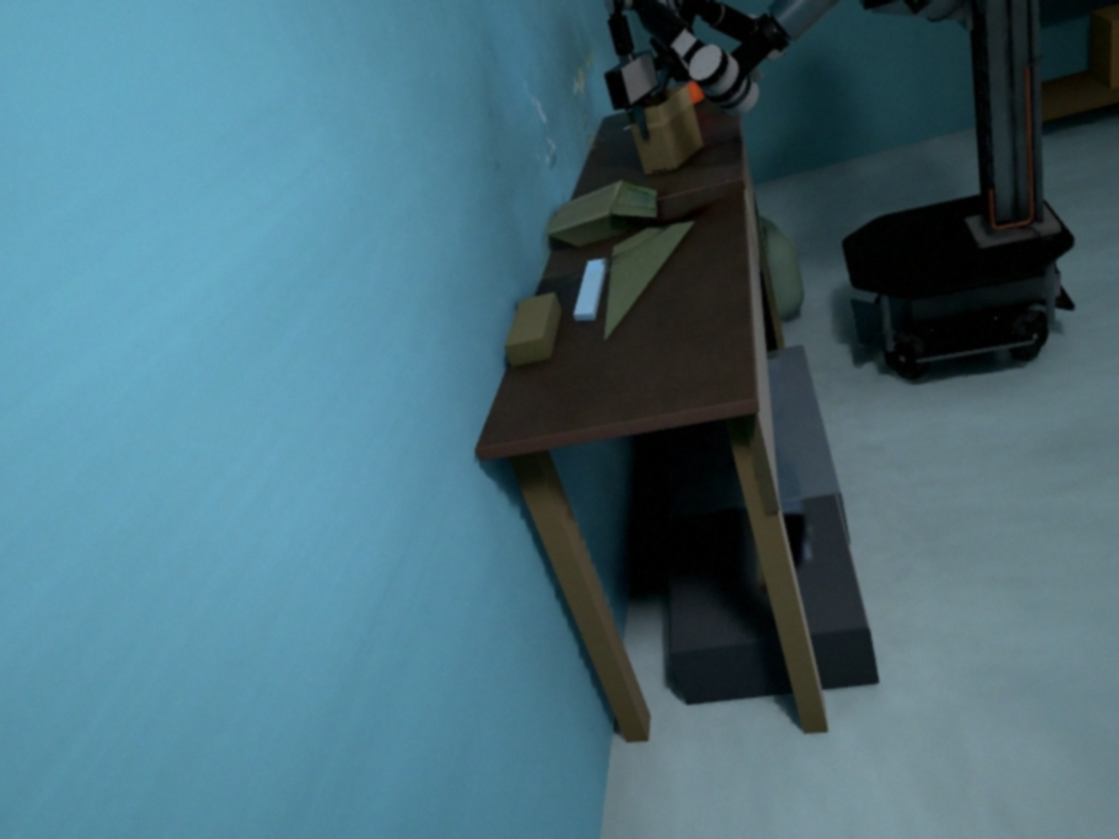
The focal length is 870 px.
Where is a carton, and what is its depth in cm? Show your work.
Location: (522, 350)
Edge pixels: (511, 324), (554, 335)
Size in pixels = √((554 - 511)² + (335 - 324)²) = 44 px
True size ≈ 7.8 cm
Distance from the camera = focal length × true size / size in pixels = 870 × 7.8 / 44 = 154.2 cm
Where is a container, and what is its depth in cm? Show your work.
Location: (627, 207)
Edge pixels: (549, 228), (656, 197)
Size in pixels = √((656 - 549)² + (228 - 197)²) = 111 px
True size ≈ 24.4 cm
Distance from the camera = focal length × true size / size in pixels = 870 × 24.4 / 111 = 191.2 cm
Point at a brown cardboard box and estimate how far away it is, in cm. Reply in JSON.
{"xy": [670, 147], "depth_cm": 202.0}
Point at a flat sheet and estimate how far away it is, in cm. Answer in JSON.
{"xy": [630, 273], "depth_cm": 162.5}
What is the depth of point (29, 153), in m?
0.618
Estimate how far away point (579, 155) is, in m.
2.295
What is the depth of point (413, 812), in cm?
96.1
